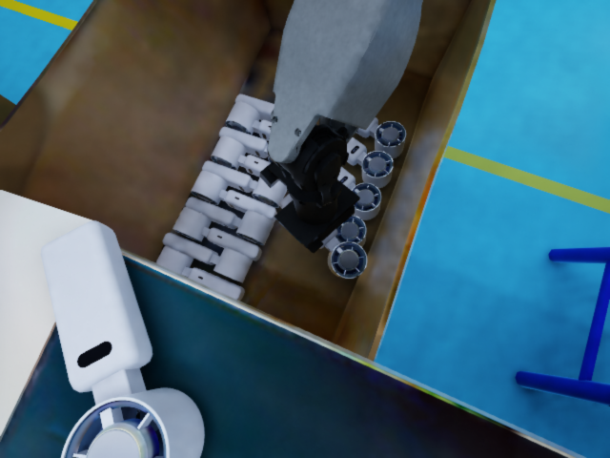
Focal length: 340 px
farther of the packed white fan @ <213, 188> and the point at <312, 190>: The packed white fan @ <213, 188>
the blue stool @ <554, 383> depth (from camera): 28.2 inches
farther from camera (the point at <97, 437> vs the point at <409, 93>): The point at <409, 93>
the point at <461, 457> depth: 7.8 inches
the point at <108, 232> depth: 9.0 inches
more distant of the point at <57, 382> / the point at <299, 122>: The point at <299, 122>
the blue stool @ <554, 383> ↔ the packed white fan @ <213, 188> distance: 31.8 inches
